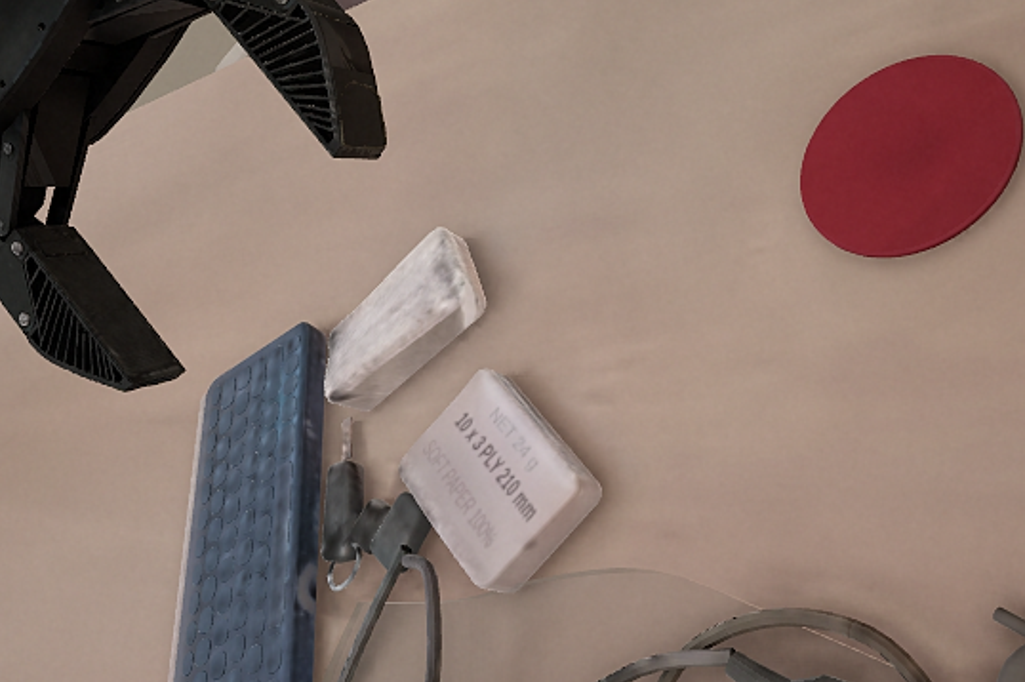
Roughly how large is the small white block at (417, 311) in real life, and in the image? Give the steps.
Physical size ≈ 11.5 cm
Edge pixels: (327, 400), (471, 259)
Size in the image = sqrt((471 - 327)^2 + (400 - 259)^2) = 202 px
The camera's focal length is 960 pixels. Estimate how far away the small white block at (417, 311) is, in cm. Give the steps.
Distance from the camera = focal length * physical size / size in the image = 960 * 11.5 / 202 = 54.7 cm
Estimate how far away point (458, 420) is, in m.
0.481
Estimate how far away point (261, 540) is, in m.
0.561
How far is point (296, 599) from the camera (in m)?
0.521
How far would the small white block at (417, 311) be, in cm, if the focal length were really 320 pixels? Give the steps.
Distance from the camera = focal length * physical size / size in the image = 320 * 11.5 / 202 = 18.2 cm
